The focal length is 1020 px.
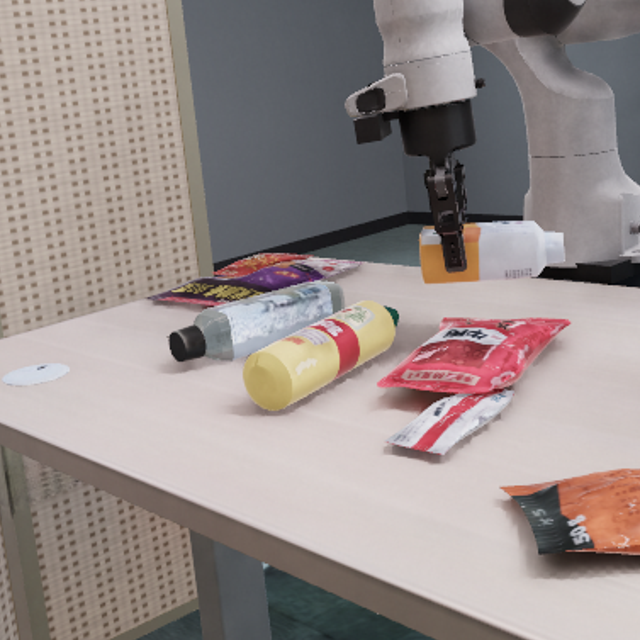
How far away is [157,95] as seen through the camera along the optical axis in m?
1.766

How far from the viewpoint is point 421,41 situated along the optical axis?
993 millimetres

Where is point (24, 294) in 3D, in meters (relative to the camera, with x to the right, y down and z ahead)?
(-0.483, -0.041, 1.635)

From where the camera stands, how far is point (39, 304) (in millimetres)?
1657

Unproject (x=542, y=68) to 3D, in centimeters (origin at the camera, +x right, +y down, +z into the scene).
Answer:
(27.9, -31.7, 128.8)

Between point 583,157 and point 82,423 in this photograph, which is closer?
point 82,423

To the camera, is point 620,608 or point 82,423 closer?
point 620,608

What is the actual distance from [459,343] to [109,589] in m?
1.104

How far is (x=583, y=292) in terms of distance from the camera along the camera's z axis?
1250 mm

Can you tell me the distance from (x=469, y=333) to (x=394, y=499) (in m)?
0.277

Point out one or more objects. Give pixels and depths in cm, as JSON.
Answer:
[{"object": "red snack bag", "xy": [505, 350], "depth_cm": 93.3}, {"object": "yellow squeeze bottle", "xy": [296, 377], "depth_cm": 91.8}]

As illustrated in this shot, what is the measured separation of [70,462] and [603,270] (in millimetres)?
720

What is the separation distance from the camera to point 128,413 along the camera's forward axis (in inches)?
38.04

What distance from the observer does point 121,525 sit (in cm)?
182.3

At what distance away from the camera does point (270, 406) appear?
36.58 inches

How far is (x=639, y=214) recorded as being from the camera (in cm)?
135.7

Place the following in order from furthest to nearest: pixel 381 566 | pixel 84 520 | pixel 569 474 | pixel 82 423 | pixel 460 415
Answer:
pixel 84 520
pixel 82 423
pixel 460 415
pixel 569 474
pixel 381 566

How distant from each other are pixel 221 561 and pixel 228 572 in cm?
2.2
